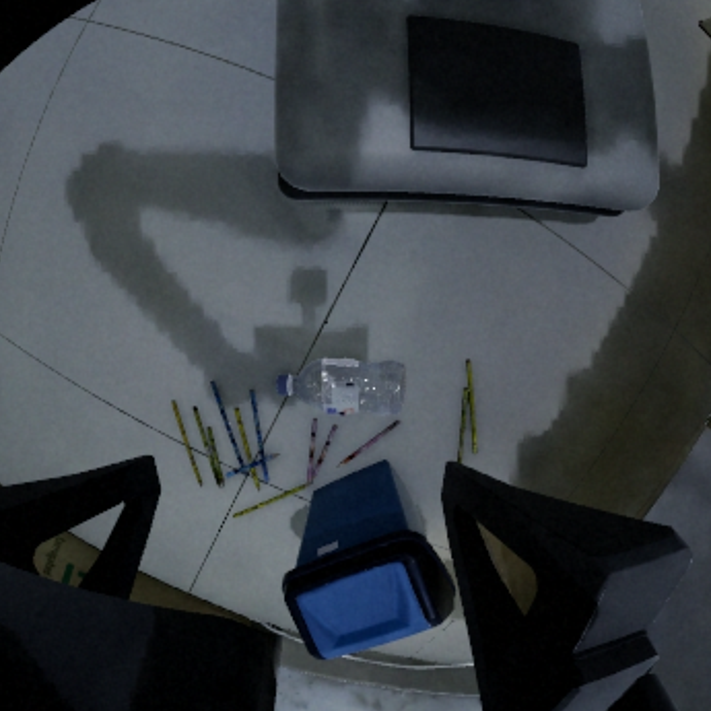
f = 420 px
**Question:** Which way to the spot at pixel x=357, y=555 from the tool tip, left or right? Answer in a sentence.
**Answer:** Measured against the claw, the spot at pixel x=357, y=555 lies right.

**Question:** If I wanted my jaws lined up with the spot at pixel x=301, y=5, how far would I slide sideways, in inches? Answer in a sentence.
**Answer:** The left/right displacement of the spot at pixel x=301, y=5 relative to the tool tip is 0.9 in left.

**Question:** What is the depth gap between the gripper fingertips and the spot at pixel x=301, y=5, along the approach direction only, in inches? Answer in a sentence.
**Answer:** Looking down the gripper's axis, the fingertips are behind the spot at pixel x=301, y=5 by 12.1 in.

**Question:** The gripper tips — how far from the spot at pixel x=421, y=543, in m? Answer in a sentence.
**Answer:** The straight-line distance between the gripper tips and the spot at pixel x=421, y=543 is 0.417 m.

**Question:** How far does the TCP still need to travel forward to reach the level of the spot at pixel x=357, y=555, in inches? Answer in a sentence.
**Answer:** The approach-axis offset between the TCP and the spot at pixel x=357, y=555 is 10.5 in.

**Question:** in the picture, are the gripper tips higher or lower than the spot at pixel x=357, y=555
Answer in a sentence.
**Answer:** In the picture, the gripper tips appear higher than the spot at pixel x=357, y=555.

